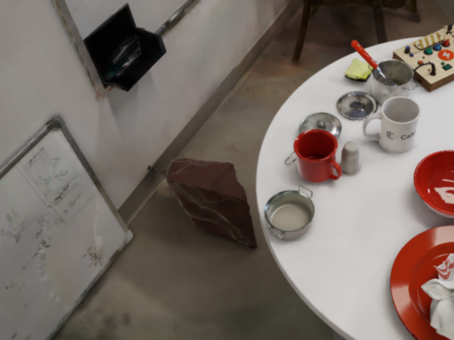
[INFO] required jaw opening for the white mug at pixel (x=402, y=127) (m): 0.113
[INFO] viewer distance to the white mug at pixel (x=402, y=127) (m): 1.102
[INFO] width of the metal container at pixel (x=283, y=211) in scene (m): 0.100
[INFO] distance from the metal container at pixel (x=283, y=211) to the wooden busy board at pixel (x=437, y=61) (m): 0.562
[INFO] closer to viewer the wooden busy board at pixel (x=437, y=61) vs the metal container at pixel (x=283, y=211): metal container
